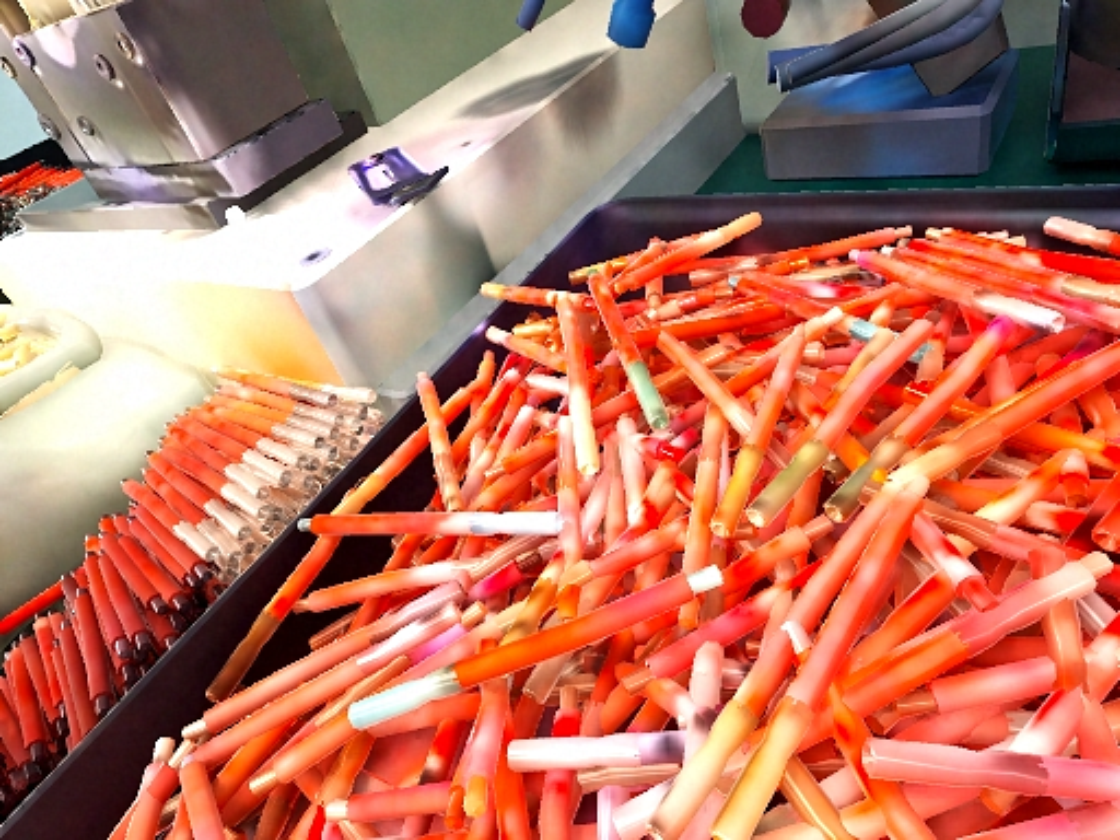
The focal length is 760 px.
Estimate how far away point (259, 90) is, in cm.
27.0
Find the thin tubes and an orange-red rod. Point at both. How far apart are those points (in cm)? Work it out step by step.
Thin tubes: at (1066, 712), depth ≈ 9.3 cm
Orange-red rod: at (624, 609), depth ≈ 11.7 cm
Difference in the image plane ≈ 5.3 cm
Depth difference = 11.7 - 9.3 = 2.4 cm
Total distance = sqrt(difference in the image plane^2 + depth difference^2) = sqrt(5.3^2 + 2.4^2) = 5.8 cm
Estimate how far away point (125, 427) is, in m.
0.27
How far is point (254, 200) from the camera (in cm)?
28.5
